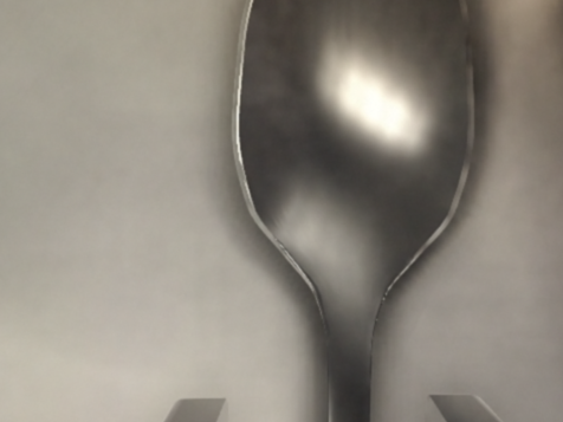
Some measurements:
Q1. Estimate the distance between the camera and the silver spoon located at [388, 128].
A1. About 17 cm from the camera.

Q2. Report the depth value at point [169, 396].
A2. Its depth is about 17 cm.

Q3. depth of point [40, 14]
A3. 18 cm from the camera.

